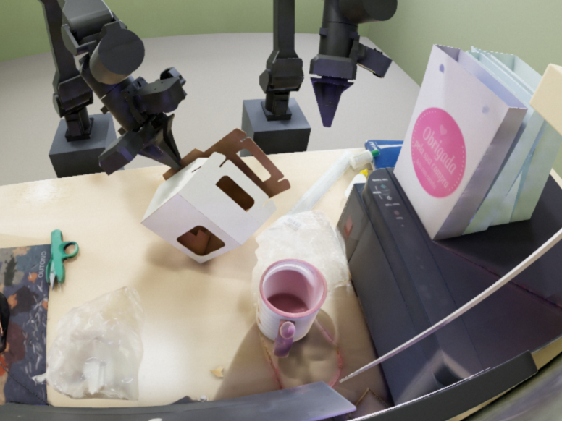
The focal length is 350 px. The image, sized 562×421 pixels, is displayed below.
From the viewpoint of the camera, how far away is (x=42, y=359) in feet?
1.298

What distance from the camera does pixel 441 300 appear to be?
1.206 ft

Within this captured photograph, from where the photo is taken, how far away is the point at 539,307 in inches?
14.39

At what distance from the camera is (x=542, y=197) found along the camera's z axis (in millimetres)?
515

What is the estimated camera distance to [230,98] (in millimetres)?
2200

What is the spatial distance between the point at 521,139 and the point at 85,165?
0.816 m

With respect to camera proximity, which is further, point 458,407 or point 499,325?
point 499,325

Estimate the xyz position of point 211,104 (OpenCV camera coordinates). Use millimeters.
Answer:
(-446, -667, 2127)

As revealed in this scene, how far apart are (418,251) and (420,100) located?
0.190m

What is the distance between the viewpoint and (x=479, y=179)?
0.346 meters

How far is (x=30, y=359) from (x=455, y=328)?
0.564 meters

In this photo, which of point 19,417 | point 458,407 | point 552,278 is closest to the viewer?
point 458,407

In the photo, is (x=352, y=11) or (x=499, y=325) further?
(x=352, y=11)

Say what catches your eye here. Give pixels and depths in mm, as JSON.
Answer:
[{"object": "clear plastic bag", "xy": [93, 351], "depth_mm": 382}]

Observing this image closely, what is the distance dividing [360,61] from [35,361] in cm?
65.0

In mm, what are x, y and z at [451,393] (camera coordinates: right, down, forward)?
(78, 87, 136)

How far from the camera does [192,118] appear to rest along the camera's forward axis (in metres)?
2.011

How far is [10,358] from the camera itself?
0.382 metres
